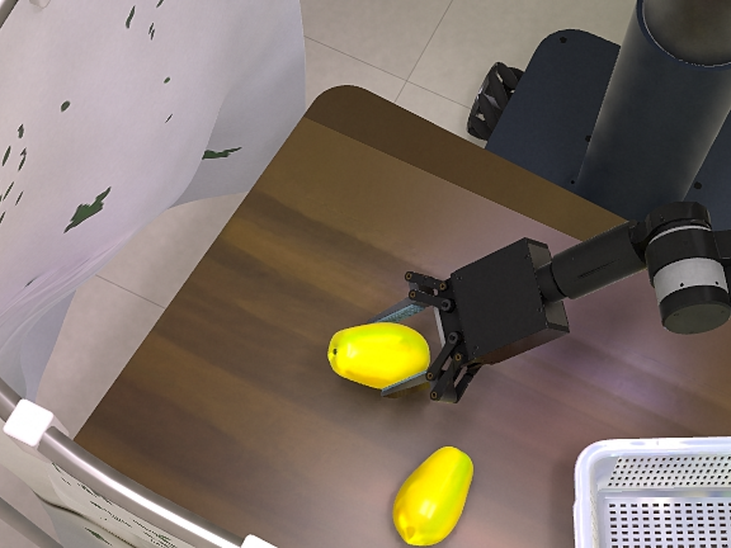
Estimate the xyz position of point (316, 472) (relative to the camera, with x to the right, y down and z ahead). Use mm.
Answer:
(-53, 215, 1401)

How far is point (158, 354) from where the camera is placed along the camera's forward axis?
1453mm

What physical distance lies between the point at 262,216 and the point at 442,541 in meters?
0.431

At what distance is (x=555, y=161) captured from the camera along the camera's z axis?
2.059 meters

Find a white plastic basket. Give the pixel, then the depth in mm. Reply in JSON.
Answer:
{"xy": [588, 469], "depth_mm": 1294}

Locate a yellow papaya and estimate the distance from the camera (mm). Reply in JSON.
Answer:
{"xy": [396, 354], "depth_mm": 1296}

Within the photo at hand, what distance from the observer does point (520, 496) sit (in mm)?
1389

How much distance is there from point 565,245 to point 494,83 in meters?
0.806

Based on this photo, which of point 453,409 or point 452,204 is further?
point 452,204

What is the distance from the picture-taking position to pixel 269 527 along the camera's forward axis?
54.29 inches

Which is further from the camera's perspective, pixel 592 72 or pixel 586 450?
pixel 592 72

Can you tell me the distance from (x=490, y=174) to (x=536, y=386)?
26.6 cm

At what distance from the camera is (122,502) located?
70.8 centimetres

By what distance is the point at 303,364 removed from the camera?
1447mm

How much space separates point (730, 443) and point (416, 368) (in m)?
0.327

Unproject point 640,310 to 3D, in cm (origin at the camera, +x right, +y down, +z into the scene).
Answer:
(31.4, 4.1, 146.8)

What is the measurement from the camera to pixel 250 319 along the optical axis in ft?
4.815

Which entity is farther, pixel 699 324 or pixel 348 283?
pixel 348 283

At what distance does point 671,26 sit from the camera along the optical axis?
1433 millimetres
